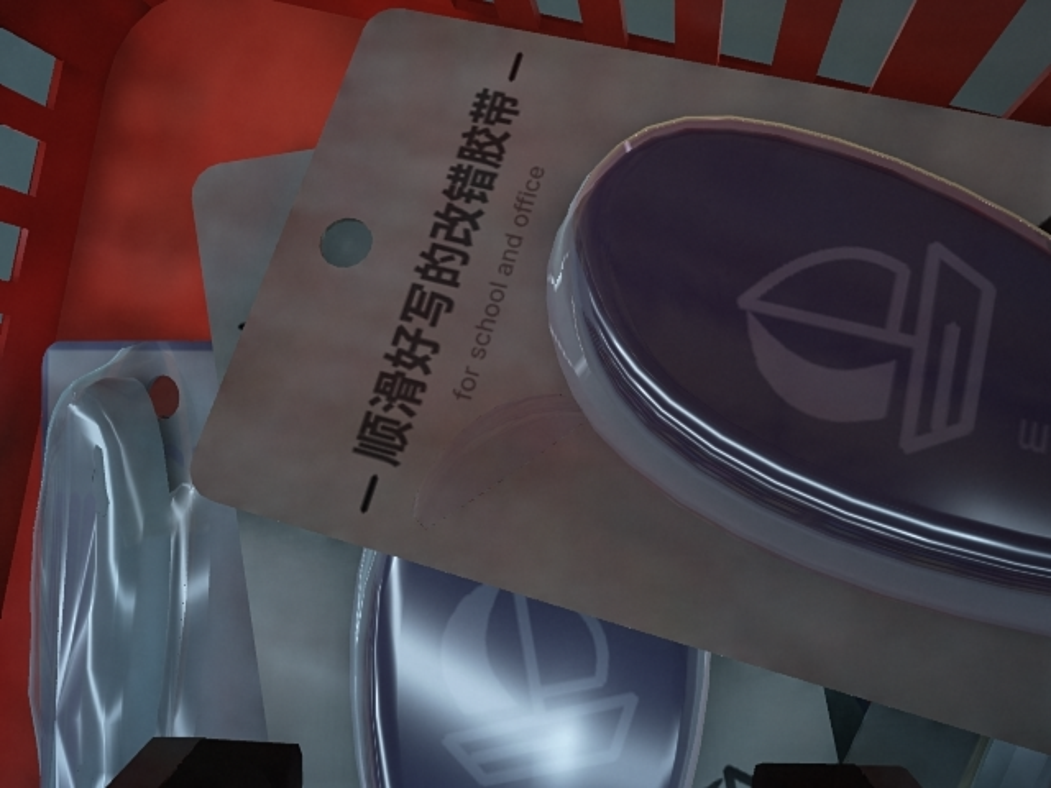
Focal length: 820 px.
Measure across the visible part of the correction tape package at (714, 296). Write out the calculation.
Physical size: about 7.3 cm
Opposite edges: (615, 623), (781, 78)
Size in pixels = sqrt((781 - 615)^2 + (623 - 78)^2) = 570 px
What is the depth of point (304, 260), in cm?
10.7
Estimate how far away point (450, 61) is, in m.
0.113
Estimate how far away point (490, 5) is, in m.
0.125
